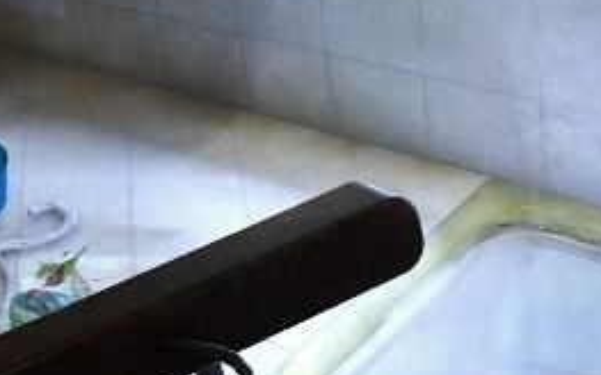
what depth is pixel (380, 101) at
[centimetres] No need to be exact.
126 cm
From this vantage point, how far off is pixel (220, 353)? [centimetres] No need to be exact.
41 cm
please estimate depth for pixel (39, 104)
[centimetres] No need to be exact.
144 cm
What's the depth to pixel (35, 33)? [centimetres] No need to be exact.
154 cm
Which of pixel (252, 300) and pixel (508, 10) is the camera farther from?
pixel (508, 10)
